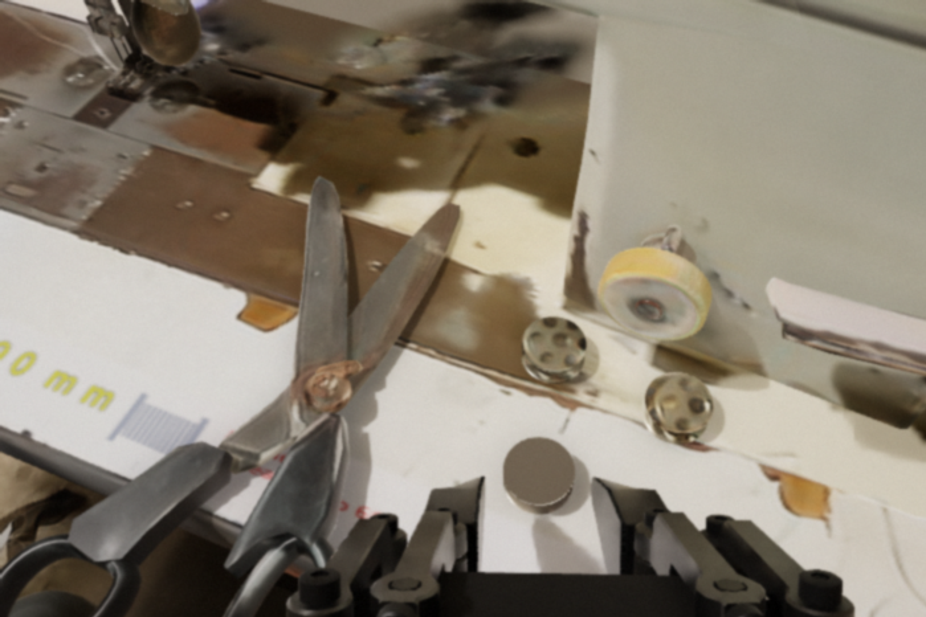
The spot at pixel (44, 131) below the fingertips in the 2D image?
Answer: No
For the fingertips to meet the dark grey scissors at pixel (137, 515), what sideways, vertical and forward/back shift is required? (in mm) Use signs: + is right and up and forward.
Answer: [-129, -13, 12]
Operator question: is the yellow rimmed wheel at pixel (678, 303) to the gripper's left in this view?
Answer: No
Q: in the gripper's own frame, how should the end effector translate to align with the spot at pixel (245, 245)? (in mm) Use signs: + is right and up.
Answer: [-121, 75]
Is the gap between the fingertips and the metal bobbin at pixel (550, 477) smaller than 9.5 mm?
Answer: No
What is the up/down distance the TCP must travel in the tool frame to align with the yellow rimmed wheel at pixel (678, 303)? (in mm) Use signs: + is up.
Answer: 56
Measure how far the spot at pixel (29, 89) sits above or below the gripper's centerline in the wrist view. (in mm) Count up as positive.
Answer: 154
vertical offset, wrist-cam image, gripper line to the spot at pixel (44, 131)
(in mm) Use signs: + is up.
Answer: 130
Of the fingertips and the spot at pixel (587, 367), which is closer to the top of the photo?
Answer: The spot at pixel (587, 367)
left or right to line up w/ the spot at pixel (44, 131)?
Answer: left
